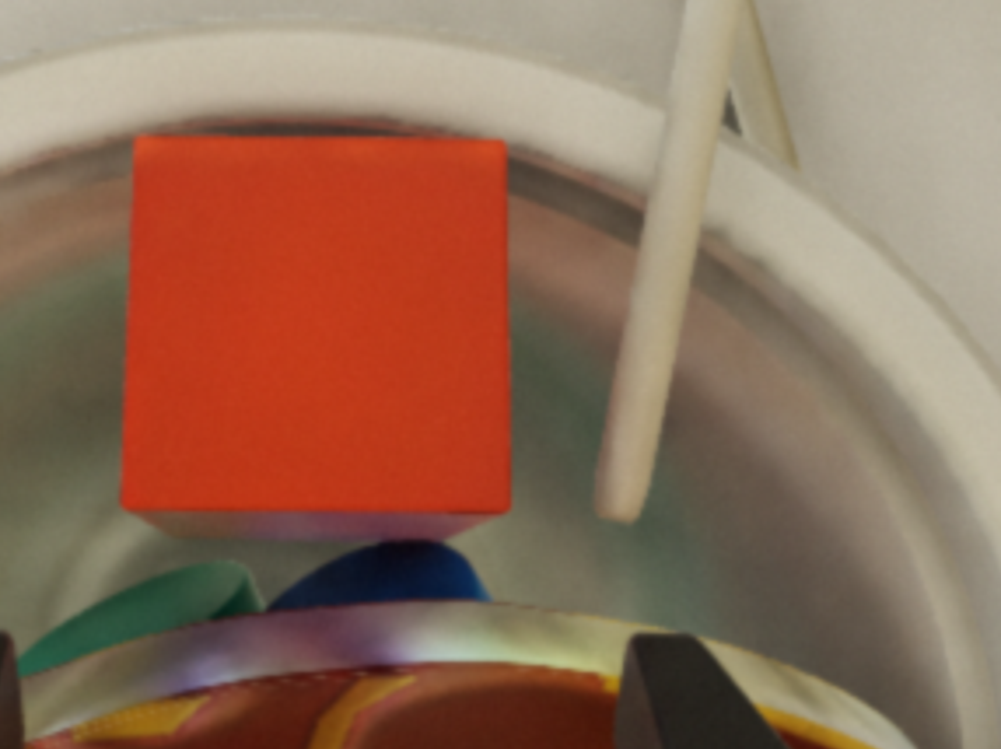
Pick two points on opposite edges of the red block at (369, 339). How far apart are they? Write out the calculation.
Real size ~ 2.9 cm
Edges: (126, 339), (507, 339)
Apparent size = 507 - 126 = 381 px
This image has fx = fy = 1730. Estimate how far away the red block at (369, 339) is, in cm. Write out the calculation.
Depth = focal length * real size / apparent size = 1730 * 2.9 / 381 = 13.2 cm
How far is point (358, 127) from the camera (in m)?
0.151
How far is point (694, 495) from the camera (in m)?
0.194
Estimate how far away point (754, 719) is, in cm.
9.7
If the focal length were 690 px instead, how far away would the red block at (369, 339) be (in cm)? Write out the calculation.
Depth = focal length * real size / apparent size = 690 * 2.9 / 381 = 5.3 cm
